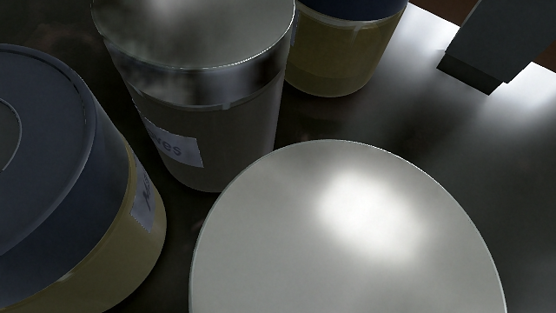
[request] Is the point at x=508, y=102 less than 20 in away from where the picture was taken?
[reply] Yes
[request] Could you check if the point at x=24, y=222 is closer to the camera than 1.5 in?
[reply] No
[request] distance camera the point at x=532, y=149
Give it in inches. Just the number.
[reply] 9.6
[request] Next: the point at x=254, y=254 or the point at x=522, y=59, which is closer to the camera?
[reply] point at x=254, y=254
[request] Depth of the point at x=519, y=174 from the viewer? Give it in inches. Just the number.
[reply] 9.2
[request] Distance of the point at x=60, y=221 from the lens? Give it in inches. Just the number.
[reply] 3.5
